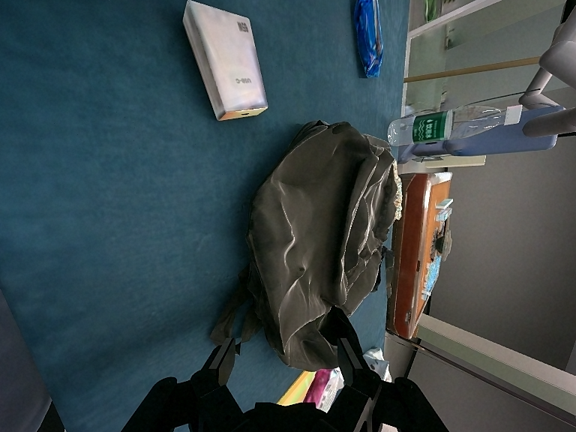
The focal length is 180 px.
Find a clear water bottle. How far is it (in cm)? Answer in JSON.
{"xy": [474, 121], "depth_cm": 37.0}
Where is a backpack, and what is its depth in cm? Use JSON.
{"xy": [336, 168], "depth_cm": 24.1}
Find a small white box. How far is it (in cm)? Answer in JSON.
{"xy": [220, 41], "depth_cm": 15.3}
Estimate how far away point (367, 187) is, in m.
0.337
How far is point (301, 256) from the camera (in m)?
0.245
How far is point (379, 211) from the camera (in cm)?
45.3
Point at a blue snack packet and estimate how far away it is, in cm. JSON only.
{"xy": [370, 28], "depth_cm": 31.4}
